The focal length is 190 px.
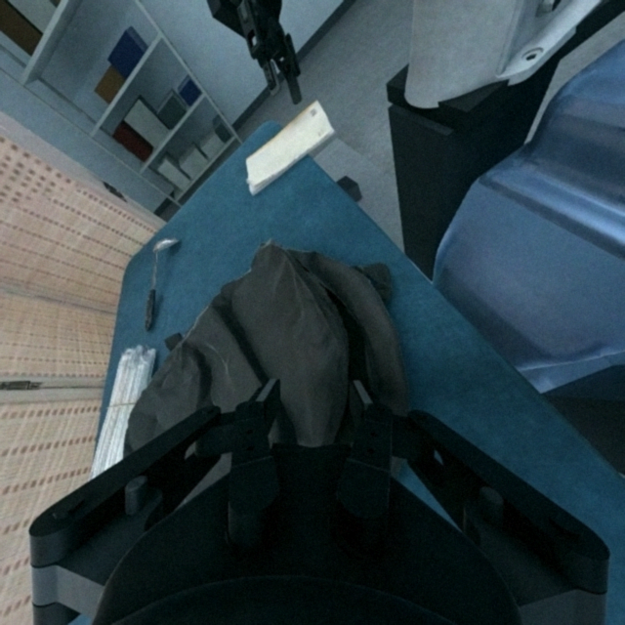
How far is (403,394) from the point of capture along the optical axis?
0.15m

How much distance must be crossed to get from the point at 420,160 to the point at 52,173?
0.86 metres

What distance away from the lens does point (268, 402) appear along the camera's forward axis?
0.11 m

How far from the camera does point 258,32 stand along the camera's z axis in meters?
0.32

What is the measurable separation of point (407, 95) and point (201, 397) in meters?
0.53

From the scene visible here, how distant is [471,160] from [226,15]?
513mm

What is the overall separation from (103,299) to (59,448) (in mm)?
571

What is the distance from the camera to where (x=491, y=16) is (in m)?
0.19

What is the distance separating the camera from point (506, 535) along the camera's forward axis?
51 millimetres

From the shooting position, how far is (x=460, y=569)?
40 mm

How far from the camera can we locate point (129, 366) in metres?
0.36

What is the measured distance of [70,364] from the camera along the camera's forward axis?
506 millimetres

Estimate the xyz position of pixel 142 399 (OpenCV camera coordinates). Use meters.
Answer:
(-0.288, 0.148, 0.327)

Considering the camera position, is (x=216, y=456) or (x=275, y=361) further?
(x=275, y=361)

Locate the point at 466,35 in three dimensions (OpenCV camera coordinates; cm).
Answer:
(16.1, -29.0, 20.2)

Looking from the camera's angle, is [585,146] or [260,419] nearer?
[260,419]

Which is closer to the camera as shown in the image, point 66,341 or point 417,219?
point 417,219
